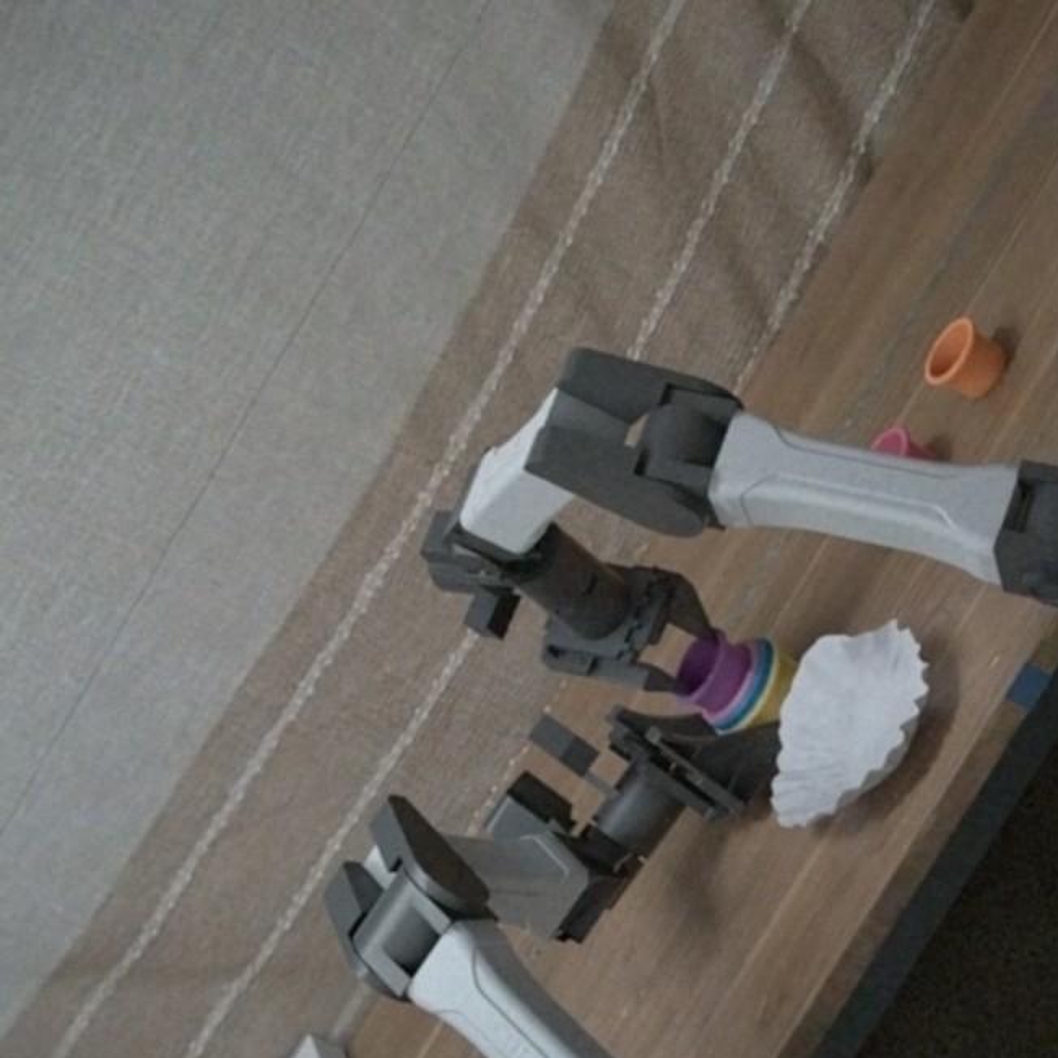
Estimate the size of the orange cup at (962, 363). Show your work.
Real size ≈ 5.2 cm
Edge pixels: (941, 385), (987, 339)
Size in the image = √((987 - 941)² + (385 - 339)²) = 65 px
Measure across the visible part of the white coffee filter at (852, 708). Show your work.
Real size ≈ 16.5 cm
Edge pixels: (804, 825), (888, 622)
Size in the image = √((888 - 804)² + (825 - 622)²) = 220 px
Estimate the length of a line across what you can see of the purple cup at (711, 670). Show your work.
Real size ≈ 5.8 cm
Edge pixels: (695, 705), (727, 640)
Size in the image = √((727 - 695)² + (705 - 640)²) = 72 px
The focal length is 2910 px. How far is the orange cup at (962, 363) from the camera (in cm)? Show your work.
Depth = focal length · real size / size in the image = 2910 · 5.2 / 65 = 232.8 cm
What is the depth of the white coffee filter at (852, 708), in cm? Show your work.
Depth = focal length · real size / size in the image = 2910 · 16.5 / 220 = 218.2 cm
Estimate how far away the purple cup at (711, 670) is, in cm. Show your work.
Depth = focal length · real size / size in the image = 2910 · 5.8 / 72 = 234.4 cm
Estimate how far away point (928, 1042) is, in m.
3.624
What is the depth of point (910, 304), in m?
2.490
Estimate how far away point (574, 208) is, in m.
2.655
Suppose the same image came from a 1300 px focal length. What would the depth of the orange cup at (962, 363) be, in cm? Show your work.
Depth = focal length · real size / size in the image = 1300 · 5.2 / 65 = 104.0 cm
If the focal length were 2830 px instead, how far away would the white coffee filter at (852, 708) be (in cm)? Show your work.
Depth = focal length · real size / size in the image = 2830 · 16.5 / 220 = 212.2 cm
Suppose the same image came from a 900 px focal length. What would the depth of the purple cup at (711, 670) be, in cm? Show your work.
Depth = focal length · real size / size in the image = 900 · 5.8 / 72 = 72.5 cm
